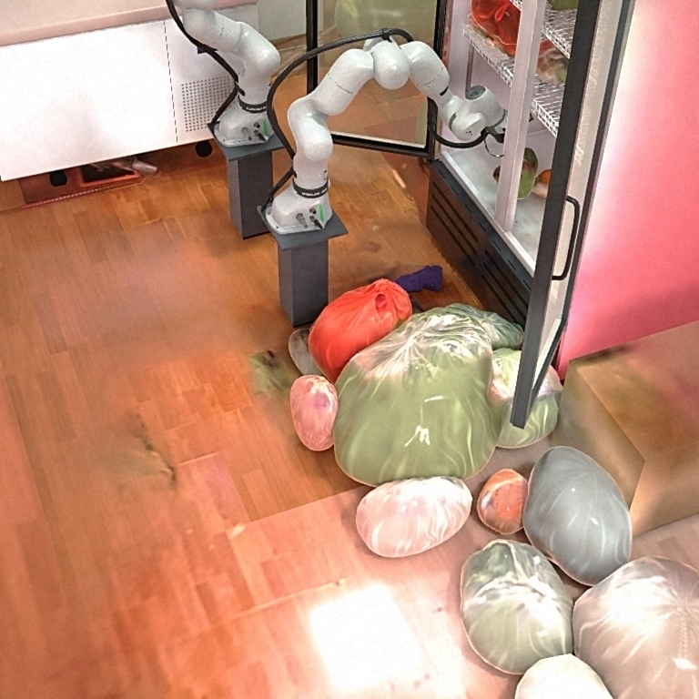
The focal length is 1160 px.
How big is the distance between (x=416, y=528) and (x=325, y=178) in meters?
1.186

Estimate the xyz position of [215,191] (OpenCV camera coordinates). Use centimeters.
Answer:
(-54.6, -64.2, 469.9)

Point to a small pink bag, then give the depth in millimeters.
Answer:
(308, 394), 3596 millimeters

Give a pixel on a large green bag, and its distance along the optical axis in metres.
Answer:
(430, 365), 3.447 metres

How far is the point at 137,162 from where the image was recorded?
475.9cm

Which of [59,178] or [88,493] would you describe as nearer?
[88,493]

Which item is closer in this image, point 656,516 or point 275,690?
point 275,690

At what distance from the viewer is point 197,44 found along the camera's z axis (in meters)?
3.907

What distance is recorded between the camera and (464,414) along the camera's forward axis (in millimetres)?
3428

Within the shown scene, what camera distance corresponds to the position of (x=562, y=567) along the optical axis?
3.374 metres

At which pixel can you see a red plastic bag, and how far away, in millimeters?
(332, 351), 3692 millimeters

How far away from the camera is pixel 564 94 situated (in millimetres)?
2597

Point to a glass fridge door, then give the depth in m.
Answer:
[598, 60], 2.776 m

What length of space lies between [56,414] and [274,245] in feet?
3.653

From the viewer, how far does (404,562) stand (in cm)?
346.1

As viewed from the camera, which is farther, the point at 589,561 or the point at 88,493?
the point at 88,493

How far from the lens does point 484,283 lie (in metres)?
4.134

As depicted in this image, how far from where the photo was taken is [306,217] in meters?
3.842

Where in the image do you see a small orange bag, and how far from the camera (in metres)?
(511,488), 3.497 metres

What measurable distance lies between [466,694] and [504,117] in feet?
6.047

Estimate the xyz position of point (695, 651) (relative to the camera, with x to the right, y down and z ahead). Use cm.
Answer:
(86.9, 75.7, 290.0)

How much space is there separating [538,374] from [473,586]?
26.68 inches
